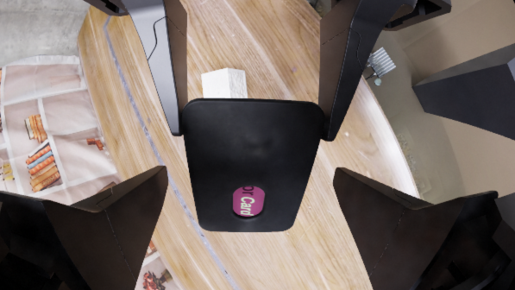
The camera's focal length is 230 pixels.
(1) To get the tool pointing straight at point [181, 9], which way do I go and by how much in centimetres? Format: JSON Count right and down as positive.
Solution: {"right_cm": -3.7, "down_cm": -8.5}
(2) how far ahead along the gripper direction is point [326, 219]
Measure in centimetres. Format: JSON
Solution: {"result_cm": 17.6}
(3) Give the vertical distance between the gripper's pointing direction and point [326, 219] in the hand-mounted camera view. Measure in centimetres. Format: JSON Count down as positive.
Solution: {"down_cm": 18.6}
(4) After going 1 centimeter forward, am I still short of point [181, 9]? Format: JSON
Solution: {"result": true}
